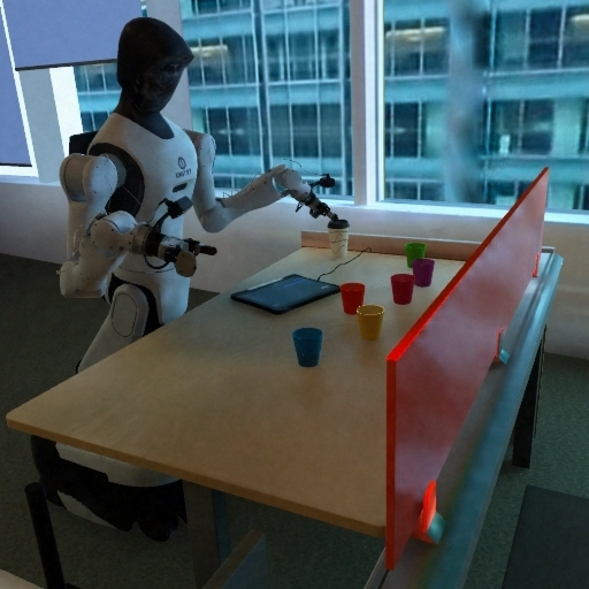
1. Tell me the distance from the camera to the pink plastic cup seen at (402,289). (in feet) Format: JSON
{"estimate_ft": 6.4}
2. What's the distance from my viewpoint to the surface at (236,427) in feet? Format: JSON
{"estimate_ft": 4.4}
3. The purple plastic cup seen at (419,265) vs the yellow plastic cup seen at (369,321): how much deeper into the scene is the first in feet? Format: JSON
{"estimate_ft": 1.3}
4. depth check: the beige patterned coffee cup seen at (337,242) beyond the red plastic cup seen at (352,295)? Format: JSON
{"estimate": true}
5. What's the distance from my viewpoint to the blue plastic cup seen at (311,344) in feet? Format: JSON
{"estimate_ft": 5.1}
